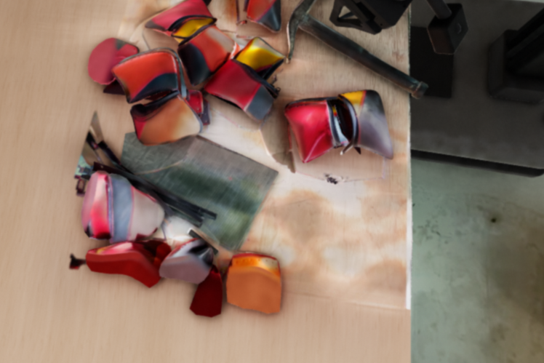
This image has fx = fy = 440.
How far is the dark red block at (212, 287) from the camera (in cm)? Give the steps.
Real span ≈ 6.0 cm
Endpoints: (203, 315), (219, 271)
Span in pixels = √((219 − 203)² + (315 − 271)²) = 47 px
Depth = focal length × real span ÷ span in pixels = 440 × 6.0 ÷ 47 = 56.2 cm
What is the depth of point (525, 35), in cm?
104.9
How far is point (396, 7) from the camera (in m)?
0.483
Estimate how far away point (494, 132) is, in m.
1.139
